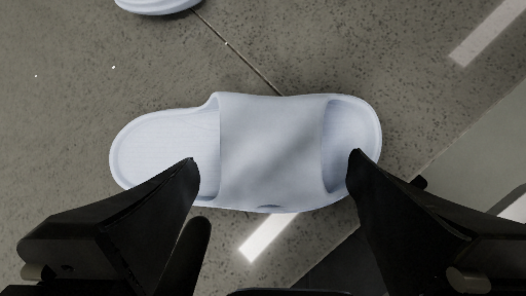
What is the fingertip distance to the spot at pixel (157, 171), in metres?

0.119 metres

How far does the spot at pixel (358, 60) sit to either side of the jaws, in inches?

right: 3.0 inches

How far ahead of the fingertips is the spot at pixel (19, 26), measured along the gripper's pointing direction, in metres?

0.178 metres

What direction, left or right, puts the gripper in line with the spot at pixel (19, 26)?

left

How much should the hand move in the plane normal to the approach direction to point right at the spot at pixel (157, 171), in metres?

left: 0.106 metres; down: 0.037 metres

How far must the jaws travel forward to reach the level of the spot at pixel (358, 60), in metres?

0.093 metres

